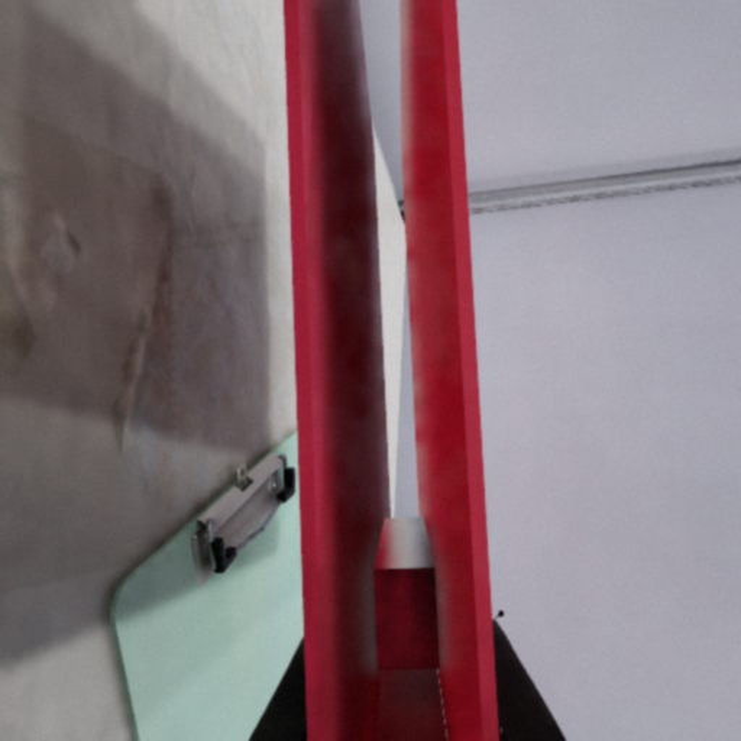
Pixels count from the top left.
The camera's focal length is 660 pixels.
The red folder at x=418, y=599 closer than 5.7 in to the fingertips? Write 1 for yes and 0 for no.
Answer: 1
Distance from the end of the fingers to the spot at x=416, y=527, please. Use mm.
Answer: approximately 144 mm
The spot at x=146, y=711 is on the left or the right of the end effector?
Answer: left
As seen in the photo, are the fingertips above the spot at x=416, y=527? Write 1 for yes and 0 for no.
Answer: 0
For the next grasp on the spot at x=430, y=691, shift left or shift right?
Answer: right
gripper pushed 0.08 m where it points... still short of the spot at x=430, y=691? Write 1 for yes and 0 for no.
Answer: 0
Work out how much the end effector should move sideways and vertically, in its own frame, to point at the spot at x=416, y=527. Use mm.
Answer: right: 10 mm; down: 86 mm
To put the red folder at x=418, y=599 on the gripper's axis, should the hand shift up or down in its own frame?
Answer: down
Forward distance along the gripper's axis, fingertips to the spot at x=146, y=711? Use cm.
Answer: approximately 8.8 cm
